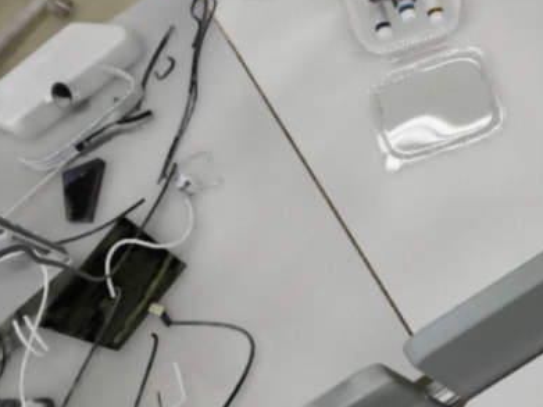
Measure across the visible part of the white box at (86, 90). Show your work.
Real size ≈ 24.7 cm
Opposite edges: (27, 138), (143, 45)
Size in the image = √((143 − 27)² + (138 − 45)²) = 149 px
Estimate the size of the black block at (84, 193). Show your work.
Real size ≈ 9.5 cm
Opposite edges: (84, 164), (84, 223)
Size in the image = 223 − 164 = 59 px
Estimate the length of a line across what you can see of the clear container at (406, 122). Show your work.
Real size ≈ 18.6 cm
Opposite edges: (373, 128), (496, 84)
Size in the image = √((496 − 373)² + (128 − 84)²) = 131 px
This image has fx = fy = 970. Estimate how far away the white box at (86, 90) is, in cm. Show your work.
Distance from the camera = focal length × real size ÷ size in the image = 970 × 24.7 ÷ 149 = 160.8 cm
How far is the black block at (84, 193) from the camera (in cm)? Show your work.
Distance from the camera = focal length × real size ÷ size in the image = 970 × 9.5 ÷ 59 = 156.2 cm
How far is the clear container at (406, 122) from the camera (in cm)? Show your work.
Distance from the camera = focal length × real size ÷ size in the image = 970 × 18.6 ÷ 131 = 137.7 cm
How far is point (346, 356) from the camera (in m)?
1.338
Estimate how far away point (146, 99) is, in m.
1.585
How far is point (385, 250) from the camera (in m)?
1.374
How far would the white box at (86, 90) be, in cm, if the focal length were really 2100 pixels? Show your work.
Distance from the camera = focal length × real size ÷ size in the image = 2100 × 24.7 ÷ 149 = 348.1 cm
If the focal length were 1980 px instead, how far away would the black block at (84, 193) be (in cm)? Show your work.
Distance from the camera = focal length × real size ÷ size in the image = 1980 × 9.5 ÷ 59 = 318.8 cm
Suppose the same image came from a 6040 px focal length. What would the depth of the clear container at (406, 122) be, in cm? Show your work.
Distance from the camera = focal length × real size ÷ size in the image = 6040 × 18.6 ÷ 131 = 857.6 cm
